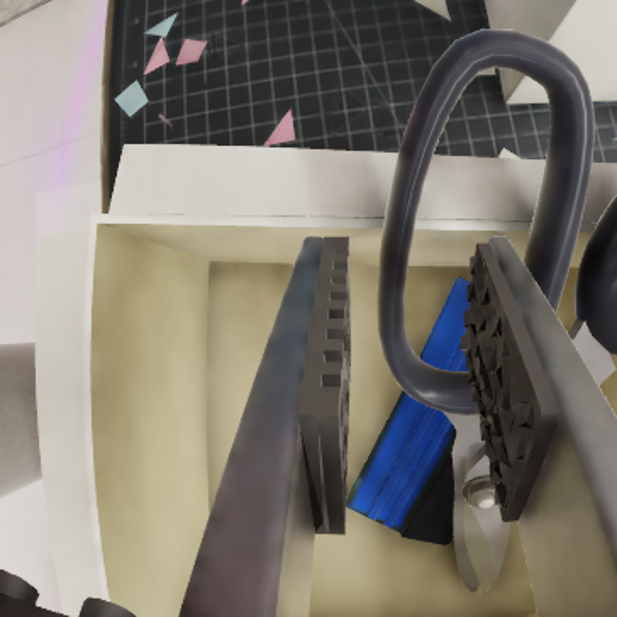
### the depth at the scissors @ 436,95?
(A) 0.166 metres (B) 0.361 metres (C) 0.035 metres (D) 0.076 metres
(D)

### The surface at 419,178 is it farther from camera than the surface at 211,202?
(A) Yes (B) No
(B)

### I'm wondering how far the surface at 497,302 is from the scissors @ 436,95.
(A) 0.036 metres (B) 0.079 metres
(A)

### I want to know how far the surface at 419,178 is from the surface at 16,411.
(A) 0.323 metres (B) 0.528 metres (C) 0.198 metres
(B)

### how far away is the surface at 350,21 from the surface at 211,202
(A) 0.295 metres (B) 0.598 metres (C) 0.146 metres
(C)

